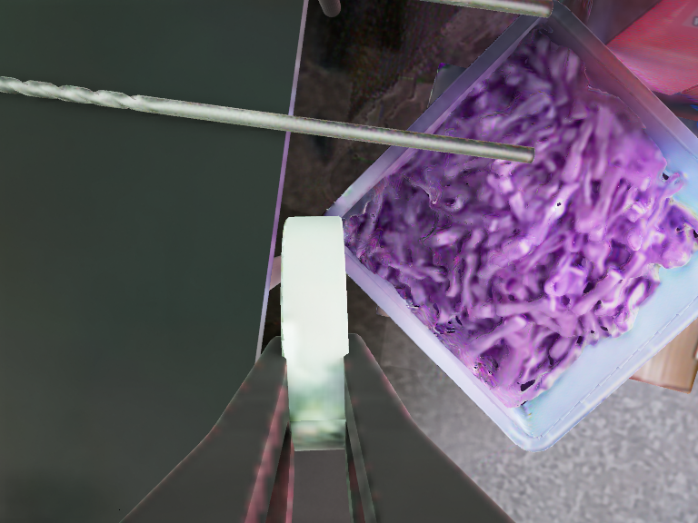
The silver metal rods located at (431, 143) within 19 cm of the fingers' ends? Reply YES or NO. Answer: YES
